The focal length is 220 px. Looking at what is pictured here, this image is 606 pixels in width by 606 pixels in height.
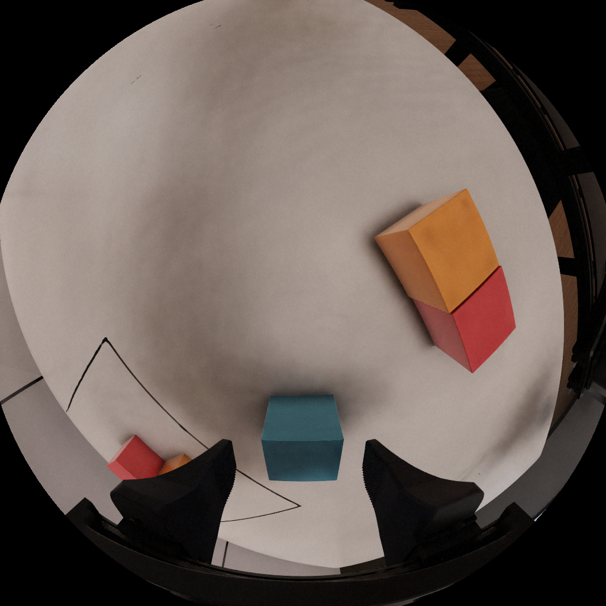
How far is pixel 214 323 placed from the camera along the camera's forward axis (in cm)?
12.0

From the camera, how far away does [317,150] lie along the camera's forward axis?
10.1cm

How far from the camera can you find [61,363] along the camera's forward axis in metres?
0.129

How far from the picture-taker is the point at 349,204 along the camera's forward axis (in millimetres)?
107

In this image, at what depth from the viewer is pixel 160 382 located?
12.9 centimetres

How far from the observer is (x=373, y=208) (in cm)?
10.8

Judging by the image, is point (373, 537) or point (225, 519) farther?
point (373, 537)

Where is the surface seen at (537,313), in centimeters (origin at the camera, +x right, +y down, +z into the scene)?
(22.1, 1.0, 12.2)

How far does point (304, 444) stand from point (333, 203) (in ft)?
0.402

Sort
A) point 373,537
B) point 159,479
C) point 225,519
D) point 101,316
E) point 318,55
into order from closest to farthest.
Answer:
point 159,479 < point 318,55 < point 101,316 < point 225,519 < point 373,537

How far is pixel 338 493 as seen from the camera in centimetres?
15.7

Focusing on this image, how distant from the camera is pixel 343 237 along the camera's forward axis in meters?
0.111

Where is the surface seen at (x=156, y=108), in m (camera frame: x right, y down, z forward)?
(-0.106, -0.140, 0.088)

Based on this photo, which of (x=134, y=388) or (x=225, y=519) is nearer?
(x=134, y=388)

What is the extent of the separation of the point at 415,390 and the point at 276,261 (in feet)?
0.411

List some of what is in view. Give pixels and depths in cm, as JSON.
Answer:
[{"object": "red block", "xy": [456, 332], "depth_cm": 8.3}, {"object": "orange block", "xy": [435, 256], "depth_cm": 7.4}, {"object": "blue block", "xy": [309, 447], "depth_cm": 9.2}]

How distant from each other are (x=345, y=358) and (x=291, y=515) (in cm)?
21.8

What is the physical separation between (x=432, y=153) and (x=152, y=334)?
216 millimetres
